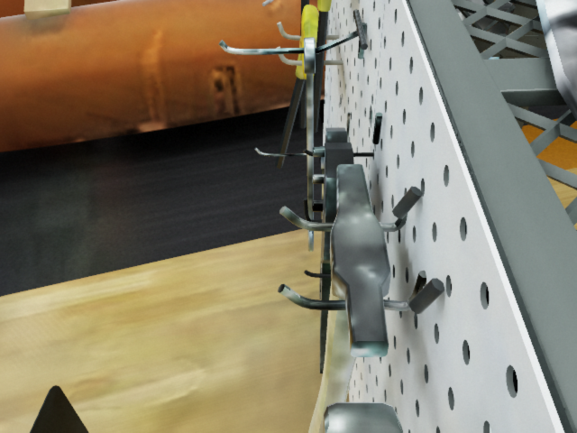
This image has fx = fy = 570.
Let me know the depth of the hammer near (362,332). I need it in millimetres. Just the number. 202
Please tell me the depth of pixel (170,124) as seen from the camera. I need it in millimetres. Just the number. 1942
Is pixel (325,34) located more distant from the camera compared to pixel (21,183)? no
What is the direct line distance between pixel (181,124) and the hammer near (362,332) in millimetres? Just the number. 1828
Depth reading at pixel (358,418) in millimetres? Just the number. 157
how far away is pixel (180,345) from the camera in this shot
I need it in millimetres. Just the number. 620
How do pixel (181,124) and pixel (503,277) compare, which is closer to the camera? pixel (503,277)
